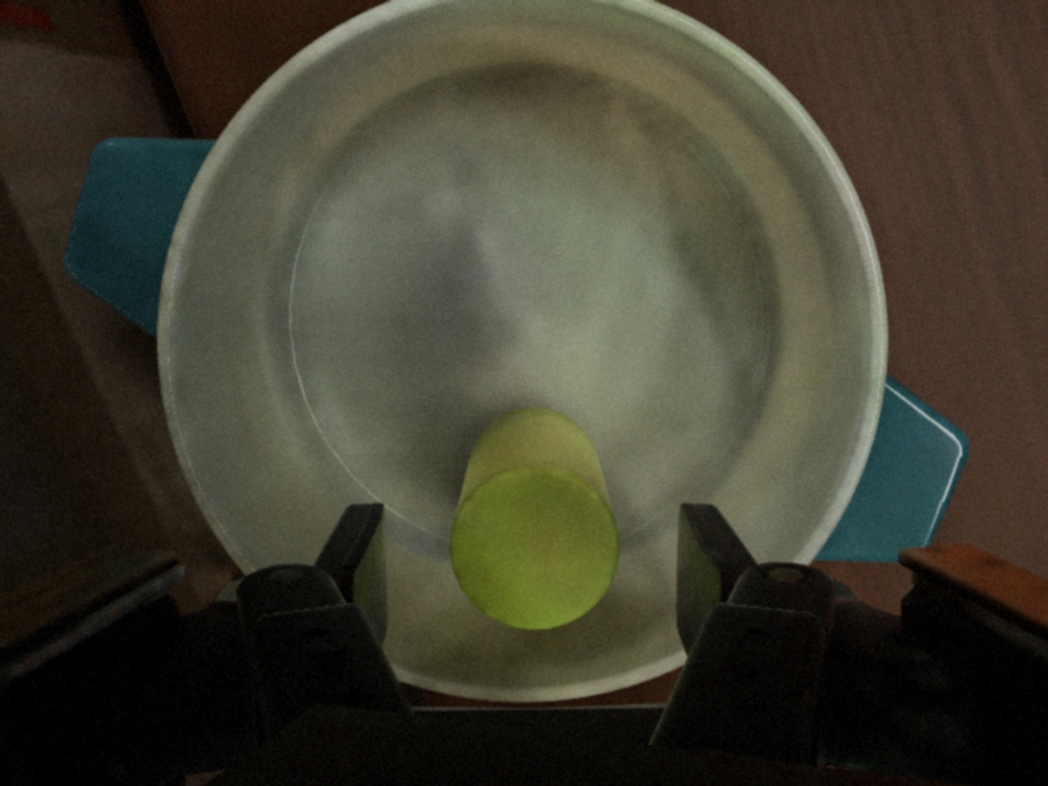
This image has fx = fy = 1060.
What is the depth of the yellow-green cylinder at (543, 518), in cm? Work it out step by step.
True size ≈ 2.8 cm
Endpoints: (454, 518), (615, 518)
Apparent size = 615 - 454 = 161 px
Depth = focal length · true size / apparent size = 1060 · 2.8 / 161 = 18.4 cm
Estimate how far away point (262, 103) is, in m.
0.175
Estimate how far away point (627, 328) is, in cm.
23.8
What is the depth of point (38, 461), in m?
0.194
